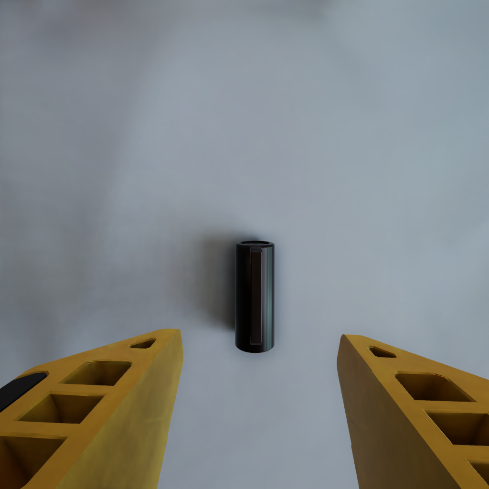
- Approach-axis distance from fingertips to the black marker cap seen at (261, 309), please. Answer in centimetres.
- About 2.6 cm.
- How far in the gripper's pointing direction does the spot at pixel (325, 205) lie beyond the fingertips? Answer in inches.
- About 2.3 in.
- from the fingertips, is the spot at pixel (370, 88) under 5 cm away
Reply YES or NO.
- NO.
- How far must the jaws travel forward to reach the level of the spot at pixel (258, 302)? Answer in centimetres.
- About 2.6 cm.
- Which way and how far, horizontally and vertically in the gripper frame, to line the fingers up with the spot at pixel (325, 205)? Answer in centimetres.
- Right: 2.8 cm, up: 2.3 cm.
